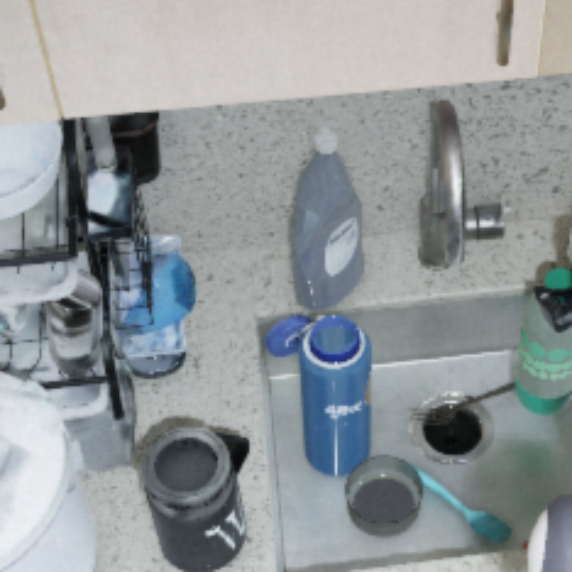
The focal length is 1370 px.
1. Measured side to side, is the black cup larger than 0.08m?
Yes
